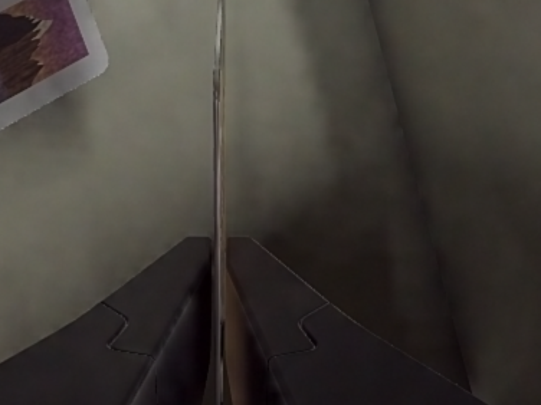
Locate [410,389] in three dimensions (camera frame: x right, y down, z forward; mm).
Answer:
(14, 18, 100)

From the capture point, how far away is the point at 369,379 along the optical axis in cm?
10.3

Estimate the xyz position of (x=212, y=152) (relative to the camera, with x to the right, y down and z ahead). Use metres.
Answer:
(-0.015, -0.013, 0.267)

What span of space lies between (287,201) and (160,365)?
0.589 feet

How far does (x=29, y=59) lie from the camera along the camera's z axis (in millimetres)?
222

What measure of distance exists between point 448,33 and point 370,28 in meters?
0.030

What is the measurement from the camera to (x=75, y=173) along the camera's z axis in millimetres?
244

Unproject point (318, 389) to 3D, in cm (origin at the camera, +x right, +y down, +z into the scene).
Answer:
(0.5, 1.8, 10.0)

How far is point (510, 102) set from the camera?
0.839 ft

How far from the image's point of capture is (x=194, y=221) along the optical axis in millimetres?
272

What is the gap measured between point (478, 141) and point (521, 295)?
0.190 feet

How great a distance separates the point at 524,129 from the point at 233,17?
77mm

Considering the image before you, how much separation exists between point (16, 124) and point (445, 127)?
0.120 m

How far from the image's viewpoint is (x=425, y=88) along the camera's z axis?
11.14 inches

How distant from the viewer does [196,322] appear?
13.7cm

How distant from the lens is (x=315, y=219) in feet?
0.982

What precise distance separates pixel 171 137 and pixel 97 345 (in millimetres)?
149

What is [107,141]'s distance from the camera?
246mm
